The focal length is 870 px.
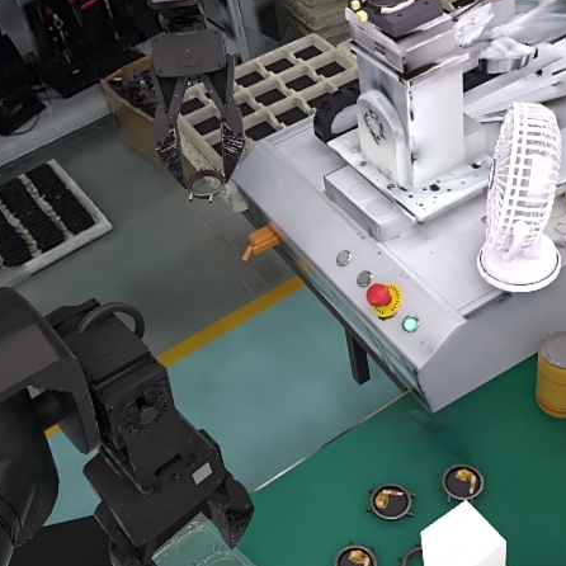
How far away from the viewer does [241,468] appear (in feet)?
6.293

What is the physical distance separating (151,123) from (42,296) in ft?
2.033

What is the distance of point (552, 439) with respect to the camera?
3.243 ft

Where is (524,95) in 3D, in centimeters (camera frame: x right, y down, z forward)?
(32.2, -25.0, 116.6)

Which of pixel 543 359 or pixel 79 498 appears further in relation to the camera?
pixel 79 498

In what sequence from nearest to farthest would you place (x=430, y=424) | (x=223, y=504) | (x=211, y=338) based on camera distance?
(x=223, y=504) → (x=430, y=424) → (x=211, y=338)

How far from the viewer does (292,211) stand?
115.5cm

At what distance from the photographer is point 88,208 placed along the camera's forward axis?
2.623 metres

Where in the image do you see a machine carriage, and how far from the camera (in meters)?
(413,168), 1.022 meters

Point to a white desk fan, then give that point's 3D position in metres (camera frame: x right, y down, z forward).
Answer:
[527, 173], at (0.232, -0.105, 0.833)

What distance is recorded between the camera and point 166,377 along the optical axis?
510 millimetres

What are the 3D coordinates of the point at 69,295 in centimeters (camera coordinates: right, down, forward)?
(-59.8, 3.4, 240.9)

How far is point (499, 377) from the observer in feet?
3.477

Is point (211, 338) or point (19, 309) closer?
point (19, 309)

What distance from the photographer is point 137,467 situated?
1.731 feet

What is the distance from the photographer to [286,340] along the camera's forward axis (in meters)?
2.162

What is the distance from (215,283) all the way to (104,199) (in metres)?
0.572

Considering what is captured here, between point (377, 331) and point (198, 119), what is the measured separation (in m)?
0.551

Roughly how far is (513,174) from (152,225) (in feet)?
6.036
